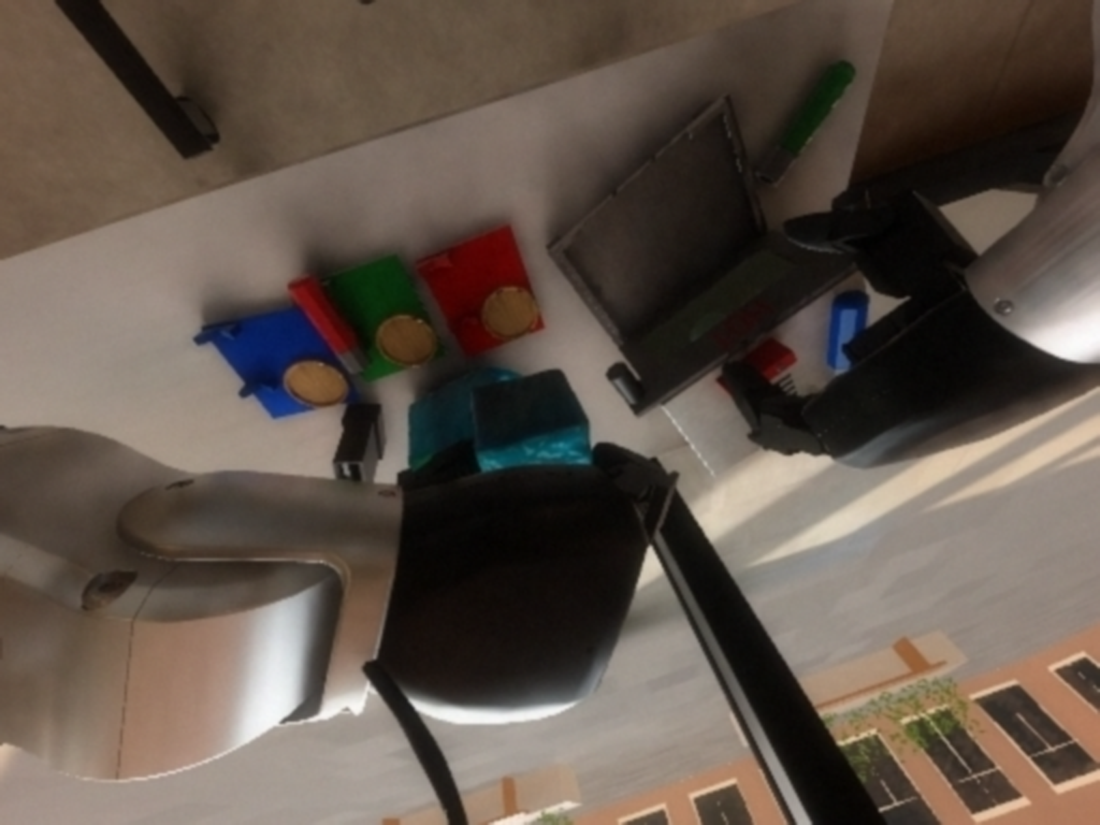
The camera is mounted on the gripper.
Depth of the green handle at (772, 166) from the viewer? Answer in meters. Maybe 0.284 m.
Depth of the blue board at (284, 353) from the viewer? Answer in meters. Maybe 0.301 m.
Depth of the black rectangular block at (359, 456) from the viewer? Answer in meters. Maybe 0.297 m.
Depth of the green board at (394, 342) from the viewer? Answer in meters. Maybe 0.315 m.
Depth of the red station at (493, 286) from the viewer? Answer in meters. Maybe 0.305 m.
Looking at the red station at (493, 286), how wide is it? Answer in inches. Close to 3.1 in.
